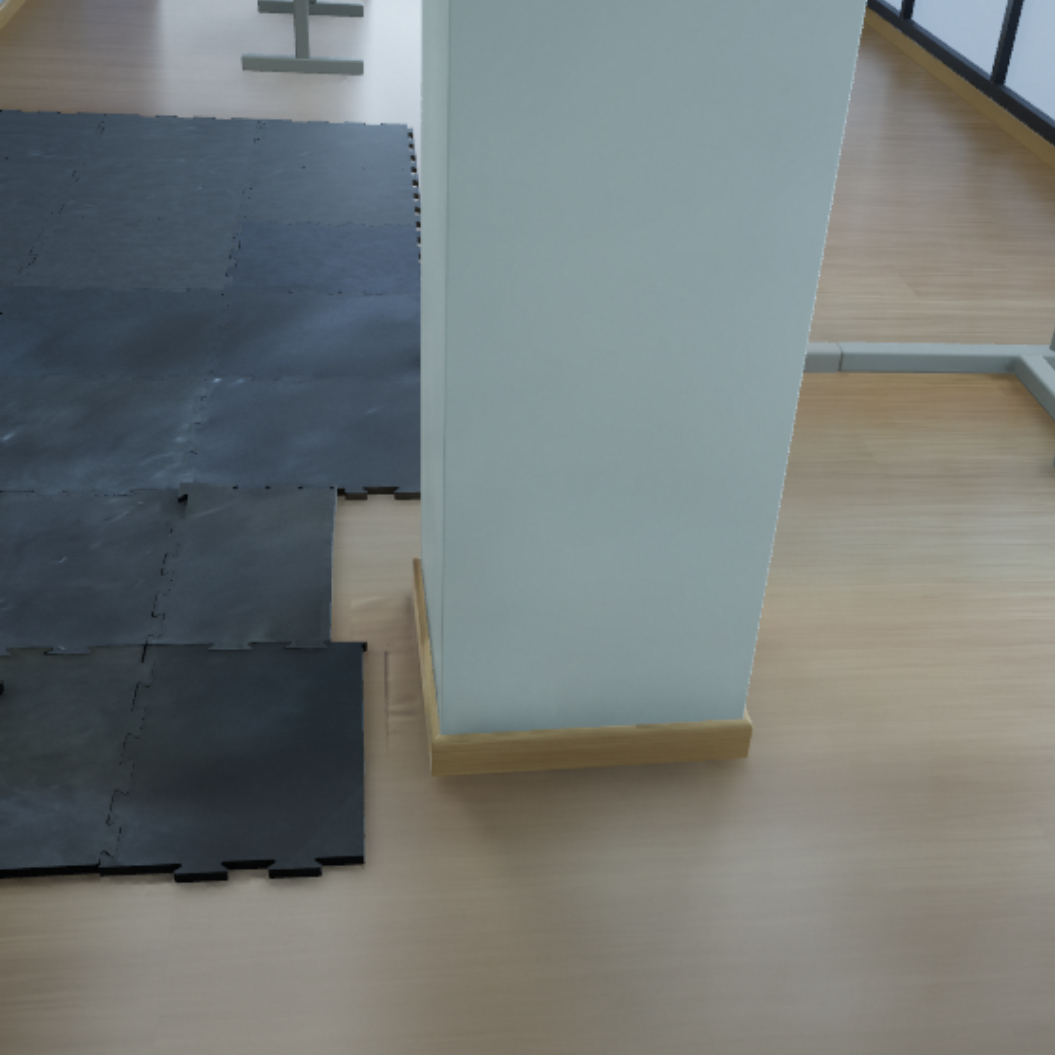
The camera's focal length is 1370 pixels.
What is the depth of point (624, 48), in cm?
146.8
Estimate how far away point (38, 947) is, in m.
1.68
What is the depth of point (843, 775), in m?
2.06
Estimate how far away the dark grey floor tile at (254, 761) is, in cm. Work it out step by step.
Physical span ≈ 33.9 cm
Edge pixels: (121, 760), (363, 762)
Apparent span = √((363 − 121)² + (762 − 760)²) = 242 px
Distance = focal length × physical span ÷ apparent span = 1370 × 33.9 ÷ 242 = 191.9 cm
